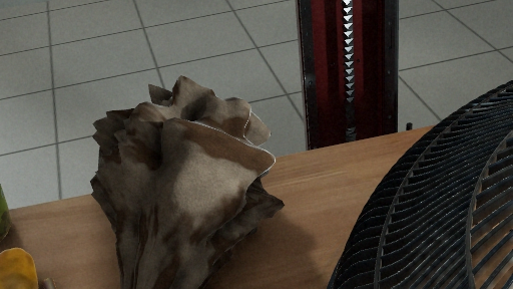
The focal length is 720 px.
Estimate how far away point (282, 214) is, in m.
0.518
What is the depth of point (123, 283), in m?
0.429
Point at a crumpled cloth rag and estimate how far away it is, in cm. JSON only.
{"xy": [204, 195], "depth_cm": 42.4}
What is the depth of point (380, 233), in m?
0.385
